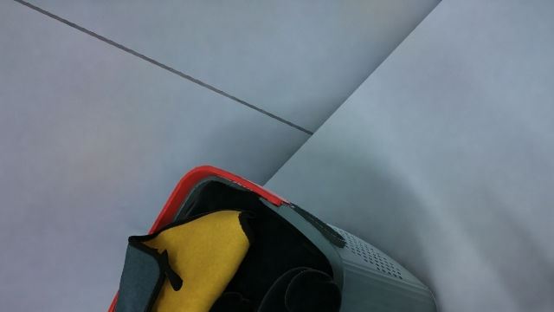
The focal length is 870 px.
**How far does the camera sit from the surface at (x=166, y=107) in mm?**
About 959 millimeters

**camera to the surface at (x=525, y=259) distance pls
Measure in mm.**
About 857 millimeters

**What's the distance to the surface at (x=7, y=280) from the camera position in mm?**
About 1053 millimeters

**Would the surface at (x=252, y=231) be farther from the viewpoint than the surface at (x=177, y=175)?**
No

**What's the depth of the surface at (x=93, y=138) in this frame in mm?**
About 946 millimeters

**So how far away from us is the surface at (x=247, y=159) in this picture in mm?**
About 1079 millimeters

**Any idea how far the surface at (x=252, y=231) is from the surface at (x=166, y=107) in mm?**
About 202 millimeters

